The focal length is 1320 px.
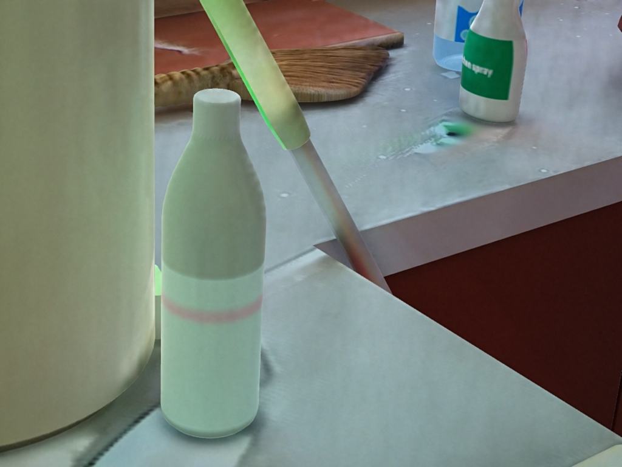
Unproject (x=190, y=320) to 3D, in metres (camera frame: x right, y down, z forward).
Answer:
(-0.074, 0.053, 0.810)

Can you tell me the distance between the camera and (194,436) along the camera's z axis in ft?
2.792

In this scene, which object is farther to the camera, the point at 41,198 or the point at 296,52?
the point at 296,52

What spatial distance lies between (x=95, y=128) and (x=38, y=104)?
0.046m

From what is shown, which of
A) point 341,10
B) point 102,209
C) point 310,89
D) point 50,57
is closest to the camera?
point 50,57

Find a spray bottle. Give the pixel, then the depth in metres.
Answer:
(500, 19), 1.355 metres

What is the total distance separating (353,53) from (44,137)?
32.71 inches

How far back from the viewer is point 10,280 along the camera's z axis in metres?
0.765

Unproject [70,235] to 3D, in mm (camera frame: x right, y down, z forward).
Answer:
(-142, 1, 780)

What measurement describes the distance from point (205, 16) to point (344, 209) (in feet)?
2.024

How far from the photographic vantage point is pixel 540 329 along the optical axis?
1.401 m

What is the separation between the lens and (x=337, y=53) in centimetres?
152.1

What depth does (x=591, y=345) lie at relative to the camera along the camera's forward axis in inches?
58.07

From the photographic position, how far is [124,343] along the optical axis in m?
0.855

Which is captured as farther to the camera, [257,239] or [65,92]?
[257,239]

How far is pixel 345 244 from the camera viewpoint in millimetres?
1113

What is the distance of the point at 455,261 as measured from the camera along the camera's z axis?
4.165 ft

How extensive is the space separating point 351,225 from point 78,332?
0.351 meters
